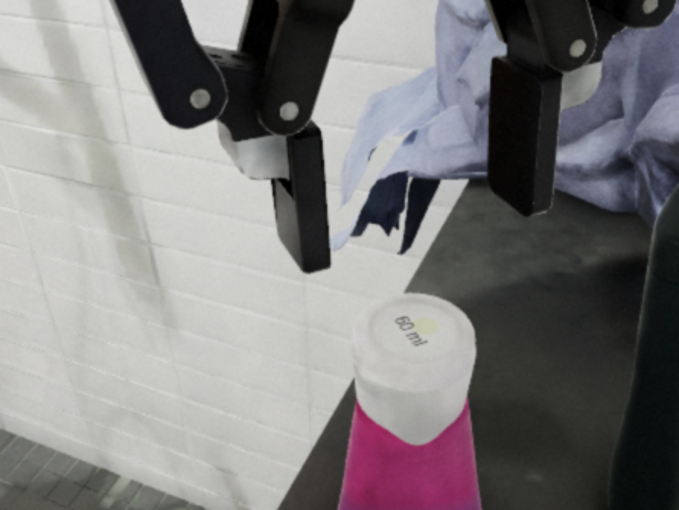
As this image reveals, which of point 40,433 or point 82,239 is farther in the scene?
point 40,433

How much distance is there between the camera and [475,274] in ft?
1.43

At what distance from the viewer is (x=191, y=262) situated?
103.2 centimetres

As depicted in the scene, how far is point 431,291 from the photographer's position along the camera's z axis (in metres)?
0.42

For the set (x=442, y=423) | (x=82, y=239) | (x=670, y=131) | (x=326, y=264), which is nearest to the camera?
(x=326, y=264)

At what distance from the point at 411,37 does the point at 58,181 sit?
552 millimetres

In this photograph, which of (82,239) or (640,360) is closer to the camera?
(640,360)

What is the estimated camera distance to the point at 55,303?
1212 millimetres

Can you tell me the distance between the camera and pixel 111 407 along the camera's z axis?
132.0 centimetres

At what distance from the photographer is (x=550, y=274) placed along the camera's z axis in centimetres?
43.5

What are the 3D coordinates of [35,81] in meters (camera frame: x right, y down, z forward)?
(-0.376, -0.215, 0.955)

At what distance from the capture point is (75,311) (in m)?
1.20

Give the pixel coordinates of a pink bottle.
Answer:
[433, 487]

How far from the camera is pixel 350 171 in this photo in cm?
62.9

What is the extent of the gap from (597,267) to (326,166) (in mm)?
457

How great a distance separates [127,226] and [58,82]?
206 millimetres

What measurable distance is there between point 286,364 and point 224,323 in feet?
0.34

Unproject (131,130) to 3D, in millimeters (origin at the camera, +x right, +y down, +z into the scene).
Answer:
(-251, -151, 939)
